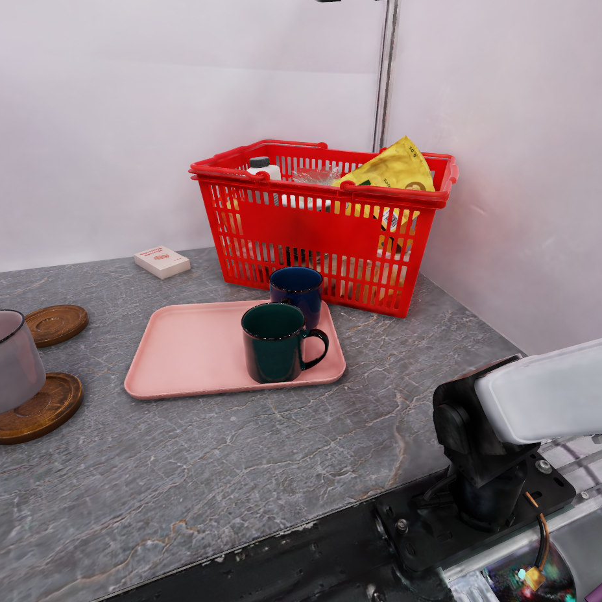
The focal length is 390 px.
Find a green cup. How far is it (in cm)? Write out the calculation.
Location: (275, 346)
Edges: (243, 346), (327, 336)
Size in the image = √((327 - 243)² + (346 - 336)²) = 85 px
Physical size ≈ 11.5 cm
Depth = focal length · physical size / size in the image = 390 · 11.5 / 85 = 52.8 cm
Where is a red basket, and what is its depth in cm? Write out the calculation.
Location: (290, 228)
Edges: (201, 191), (428, 237)
Size in the image = √((428 - 201)² + (237 - 191)²) = 232 px
Physical size ≈ 40.4 cm
Depth = focal length · physical size / size in the image = 390 · 40.4 / 232 = 67.9 cm
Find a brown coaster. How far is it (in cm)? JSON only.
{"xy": [67, 323], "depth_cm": 65.5}
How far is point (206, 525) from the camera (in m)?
0.381
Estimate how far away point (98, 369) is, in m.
0.571
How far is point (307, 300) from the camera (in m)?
0.621
